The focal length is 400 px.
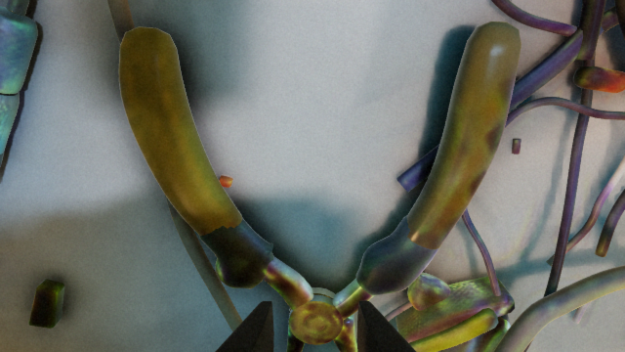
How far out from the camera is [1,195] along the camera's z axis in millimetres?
143

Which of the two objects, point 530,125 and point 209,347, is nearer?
point 530,125

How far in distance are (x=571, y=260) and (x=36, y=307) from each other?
0.205m

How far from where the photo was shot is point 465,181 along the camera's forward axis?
121 mm

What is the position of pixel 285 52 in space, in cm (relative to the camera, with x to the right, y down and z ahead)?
(-0.8, -3.8, 12.4)

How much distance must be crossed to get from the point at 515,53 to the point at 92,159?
0.136 meters

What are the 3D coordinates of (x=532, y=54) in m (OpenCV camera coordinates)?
(0.069, -0.038, 0.124)

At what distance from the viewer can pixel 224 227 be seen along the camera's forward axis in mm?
133

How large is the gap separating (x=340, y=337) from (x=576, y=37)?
12.9 cm

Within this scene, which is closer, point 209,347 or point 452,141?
point 452,141

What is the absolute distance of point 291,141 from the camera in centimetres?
13.5

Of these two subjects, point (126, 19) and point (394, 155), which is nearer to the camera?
point (126, 19)

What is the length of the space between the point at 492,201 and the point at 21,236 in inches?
6.84

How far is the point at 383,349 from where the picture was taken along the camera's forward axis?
0.077 metres

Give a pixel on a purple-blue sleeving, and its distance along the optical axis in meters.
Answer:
[534, 84], 0.123 meters

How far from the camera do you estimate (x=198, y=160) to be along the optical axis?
12.6 cm

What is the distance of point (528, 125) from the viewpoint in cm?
13.3

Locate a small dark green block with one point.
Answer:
(52, 304)

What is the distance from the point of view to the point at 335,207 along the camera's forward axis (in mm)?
144
